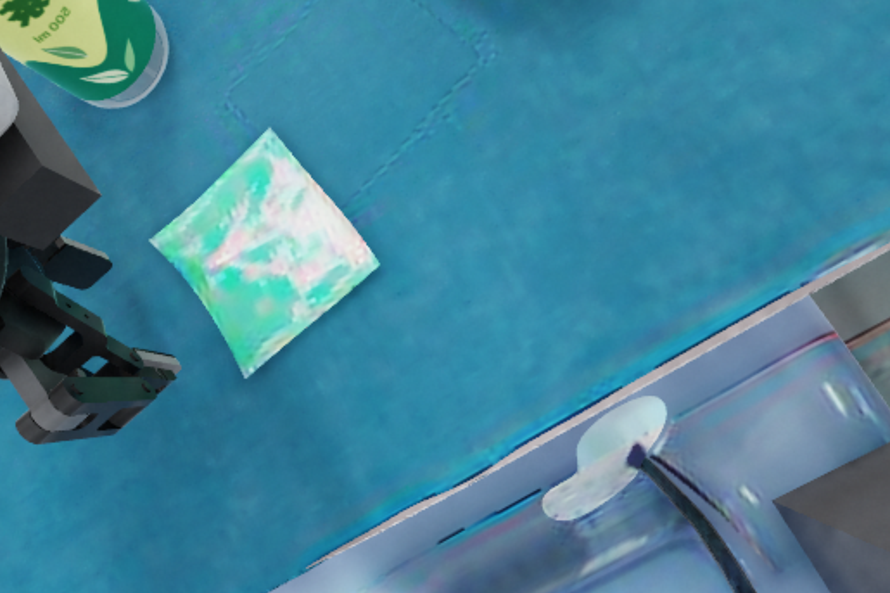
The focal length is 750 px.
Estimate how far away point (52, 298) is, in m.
0.288
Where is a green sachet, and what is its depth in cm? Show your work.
Position in the image: (279, 255)
Edge pixels: (201, 300), (326, 195)
Span in the image = √((326 − 201)² + (300 − 195)²) = 163 px
Actual span ≈ 8.8 cm
Depth = focal length × actual span / span in the image = 750 × 8.8 / 163 = 40.5 cm
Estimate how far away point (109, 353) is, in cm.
31.4
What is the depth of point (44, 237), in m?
0.223
